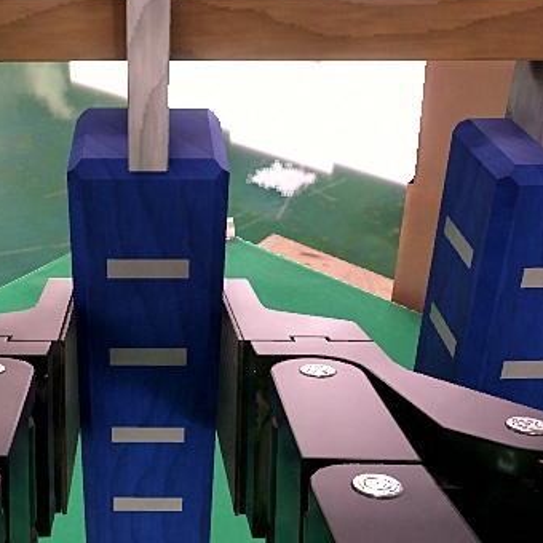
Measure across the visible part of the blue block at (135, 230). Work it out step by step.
True span: about 2.1 cm
Endpoints: (70, 230), (226, 230)
Span in pixels = 226 - 70 = 156 px
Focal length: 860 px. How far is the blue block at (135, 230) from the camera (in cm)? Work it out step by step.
Depth = focal length * true span / span in pixels = 860 * 2.1 / 156 = 11.6 cm
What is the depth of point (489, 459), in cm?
7.3
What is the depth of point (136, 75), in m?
0.103
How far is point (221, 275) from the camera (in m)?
0.118
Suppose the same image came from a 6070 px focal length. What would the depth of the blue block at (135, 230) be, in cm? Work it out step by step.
Depth = focal length * true span / span in pixels = 6070 * 2.1 / 156 = 81.7 cm
